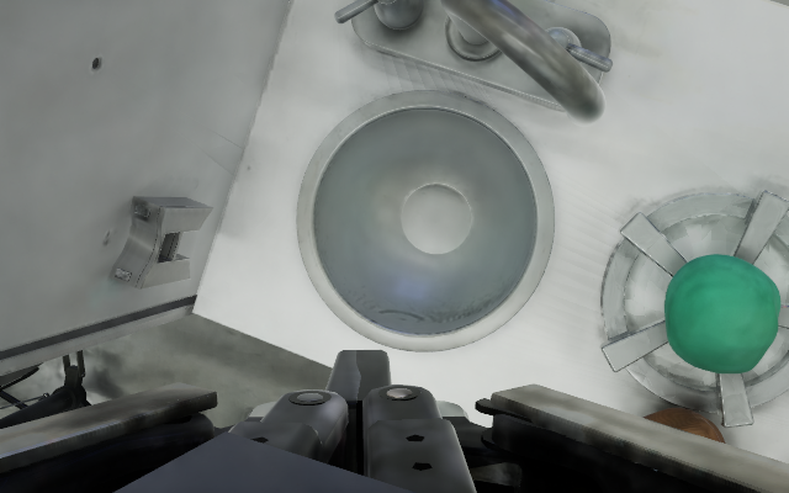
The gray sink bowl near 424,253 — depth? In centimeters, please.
65.7 cm
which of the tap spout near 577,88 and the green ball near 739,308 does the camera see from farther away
the green ball
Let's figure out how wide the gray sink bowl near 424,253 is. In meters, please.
0.165 m
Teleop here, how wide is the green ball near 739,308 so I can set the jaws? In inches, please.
2.4 in
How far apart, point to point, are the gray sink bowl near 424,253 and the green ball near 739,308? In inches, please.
9.1 in
